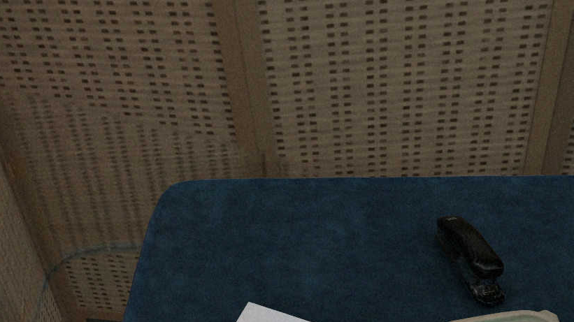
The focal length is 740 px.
Question: Need to know how long the black stapler at <464, 254> is before moving on. I need it in cm. Answer in JSON.
Answer: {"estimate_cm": 12.1}

